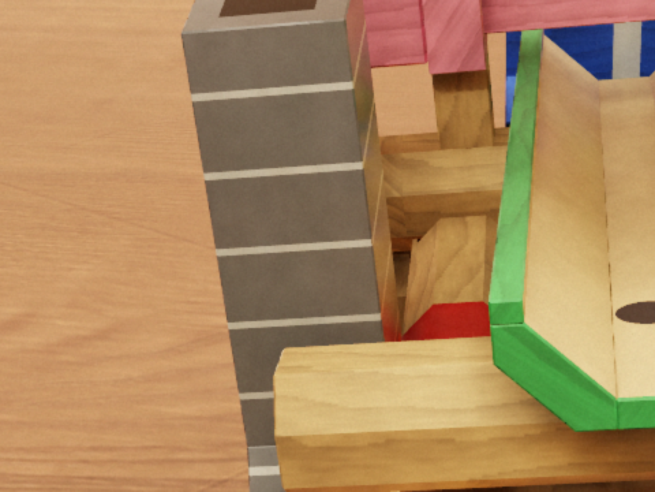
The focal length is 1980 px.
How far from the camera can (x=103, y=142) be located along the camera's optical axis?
642 millimetres

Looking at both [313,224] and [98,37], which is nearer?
[313,224]

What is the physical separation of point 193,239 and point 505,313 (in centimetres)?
34.5

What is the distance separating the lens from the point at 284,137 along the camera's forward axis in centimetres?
29.5

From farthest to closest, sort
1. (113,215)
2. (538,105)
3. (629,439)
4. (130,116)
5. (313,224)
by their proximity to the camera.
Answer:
(130,116)
(113,215)
(538,105)
(313,224)
(629,439)

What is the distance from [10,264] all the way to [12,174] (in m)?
0.065

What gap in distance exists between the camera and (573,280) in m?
0.261

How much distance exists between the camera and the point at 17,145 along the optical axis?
0.649 meters

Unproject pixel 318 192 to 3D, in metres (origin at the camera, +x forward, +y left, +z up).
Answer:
(0.299, 0.001, 0.008)

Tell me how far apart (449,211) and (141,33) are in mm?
388

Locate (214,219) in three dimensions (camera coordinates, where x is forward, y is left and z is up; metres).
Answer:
(0.303, 0.017, 0.004)

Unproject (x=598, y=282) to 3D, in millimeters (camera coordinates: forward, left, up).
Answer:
(269, -37, -5)

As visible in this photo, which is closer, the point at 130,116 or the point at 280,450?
the point at 280,450

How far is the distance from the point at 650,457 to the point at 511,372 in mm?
34

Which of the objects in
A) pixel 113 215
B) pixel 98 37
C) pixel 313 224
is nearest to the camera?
pixel 313 224

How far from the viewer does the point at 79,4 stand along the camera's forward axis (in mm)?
767

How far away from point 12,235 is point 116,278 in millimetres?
49

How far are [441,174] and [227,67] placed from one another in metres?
0.078

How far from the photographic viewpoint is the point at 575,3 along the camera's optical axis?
1.130 ft

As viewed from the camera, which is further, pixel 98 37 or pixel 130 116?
pixel 98 37

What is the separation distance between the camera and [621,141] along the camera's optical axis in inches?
13.61

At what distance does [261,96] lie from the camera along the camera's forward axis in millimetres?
293

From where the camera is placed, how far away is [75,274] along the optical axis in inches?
22.05
